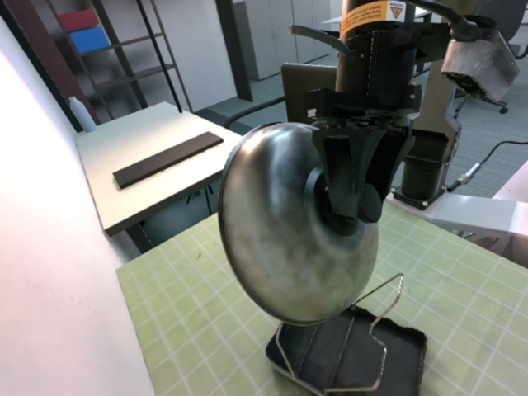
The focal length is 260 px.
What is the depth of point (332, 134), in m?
0.21
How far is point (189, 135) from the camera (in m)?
1.24
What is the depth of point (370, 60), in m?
0.20
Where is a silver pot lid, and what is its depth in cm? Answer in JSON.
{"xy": [266, 186], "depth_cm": 21.6}
